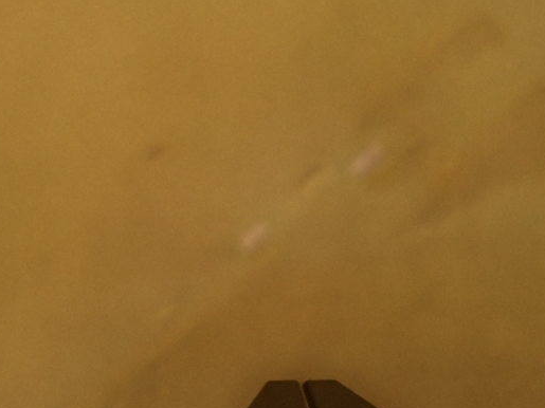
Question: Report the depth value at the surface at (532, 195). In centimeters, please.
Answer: I'd say 15 centimeters.

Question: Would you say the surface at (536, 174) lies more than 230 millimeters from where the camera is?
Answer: no

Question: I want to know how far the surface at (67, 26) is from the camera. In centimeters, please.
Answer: It's 14 centimeters away.

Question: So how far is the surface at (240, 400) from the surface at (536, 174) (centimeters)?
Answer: That's roughly 6 centimeters.

